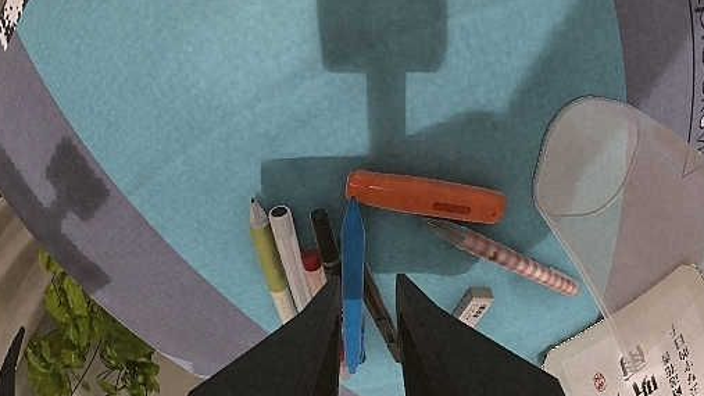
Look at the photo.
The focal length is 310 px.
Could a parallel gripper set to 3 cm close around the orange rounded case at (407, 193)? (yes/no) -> yes
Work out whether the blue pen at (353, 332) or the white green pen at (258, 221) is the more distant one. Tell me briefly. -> Probably the blue pen.
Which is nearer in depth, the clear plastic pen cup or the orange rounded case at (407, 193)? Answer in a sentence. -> The clear plastic pen cup sits closer.
